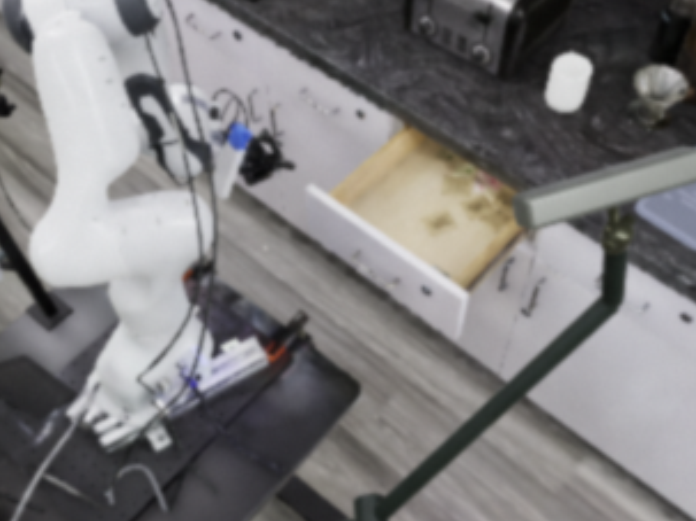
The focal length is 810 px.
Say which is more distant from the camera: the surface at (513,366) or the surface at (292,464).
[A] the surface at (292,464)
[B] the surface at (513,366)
B
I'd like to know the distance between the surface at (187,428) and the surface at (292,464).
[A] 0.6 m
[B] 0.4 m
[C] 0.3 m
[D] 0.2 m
D
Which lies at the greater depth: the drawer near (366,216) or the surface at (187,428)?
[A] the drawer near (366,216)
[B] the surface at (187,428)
A
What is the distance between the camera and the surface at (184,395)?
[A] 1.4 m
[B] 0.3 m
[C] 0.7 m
A
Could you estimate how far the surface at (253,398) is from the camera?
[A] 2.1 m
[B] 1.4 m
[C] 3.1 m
B
